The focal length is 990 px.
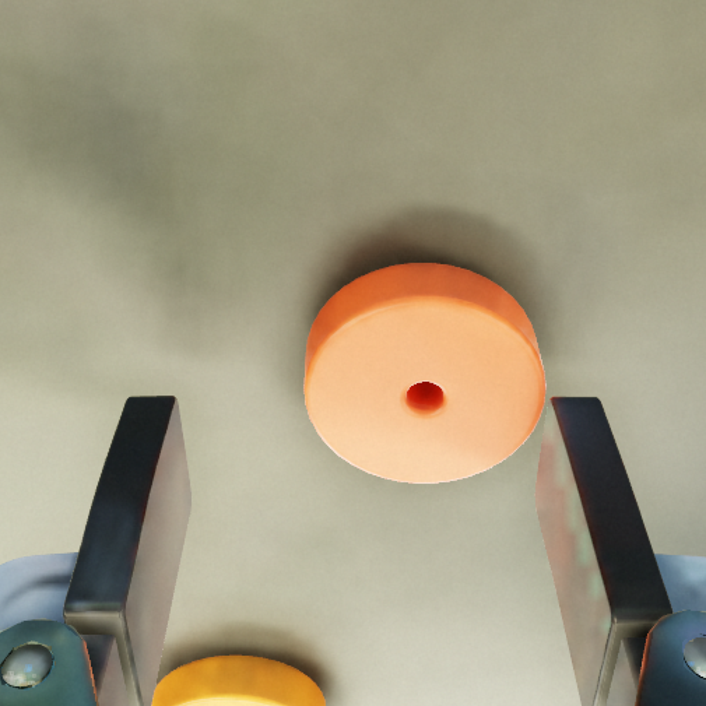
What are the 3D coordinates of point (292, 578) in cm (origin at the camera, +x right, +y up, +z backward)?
(-1.1, -4.1, -18.4)

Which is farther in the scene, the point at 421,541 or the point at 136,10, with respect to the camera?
the point at 421,541

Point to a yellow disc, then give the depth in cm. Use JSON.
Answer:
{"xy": [234, 701], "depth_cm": 18.9}

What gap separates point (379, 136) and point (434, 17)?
0.68 inches

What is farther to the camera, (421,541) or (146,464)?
(421,541)

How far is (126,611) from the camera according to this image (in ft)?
0.35

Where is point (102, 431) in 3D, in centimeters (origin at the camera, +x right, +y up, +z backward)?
(-4.0, -1.3, -16.2)

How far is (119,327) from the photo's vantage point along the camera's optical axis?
0.15 meters

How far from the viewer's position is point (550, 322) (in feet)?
0.48

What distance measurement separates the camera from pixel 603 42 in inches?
4.75

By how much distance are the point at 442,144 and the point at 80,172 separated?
1.91 inches

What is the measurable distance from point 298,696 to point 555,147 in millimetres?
119

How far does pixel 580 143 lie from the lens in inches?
5.09

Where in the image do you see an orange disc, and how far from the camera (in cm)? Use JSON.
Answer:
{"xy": [449, 399], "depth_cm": 14.3}

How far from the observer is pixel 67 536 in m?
0.18

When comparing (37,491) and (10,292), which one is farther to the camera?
(37,491)

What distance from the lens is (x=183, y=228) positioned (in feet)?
0.45

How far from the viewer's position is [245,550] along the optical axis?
17.9 cm

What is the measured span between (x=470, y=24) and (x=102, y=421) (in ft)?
0.28
